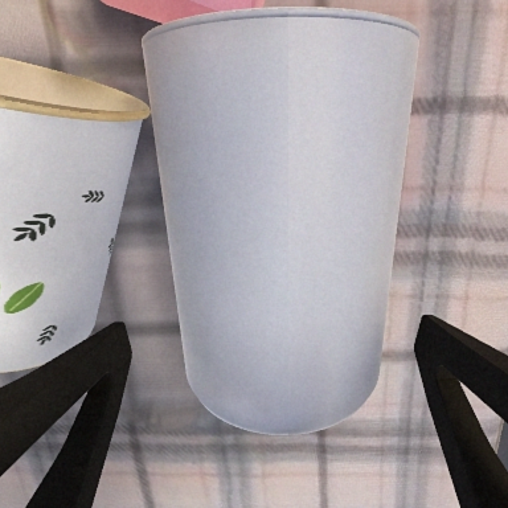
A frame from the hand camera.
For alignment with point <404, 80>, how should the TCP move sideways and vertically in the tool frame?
Right by 1.2in, then up by 2.8in.
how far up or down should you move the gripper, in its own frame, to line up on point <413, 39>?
Up by 3.1in.
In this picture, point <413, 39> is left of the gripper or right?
Right.
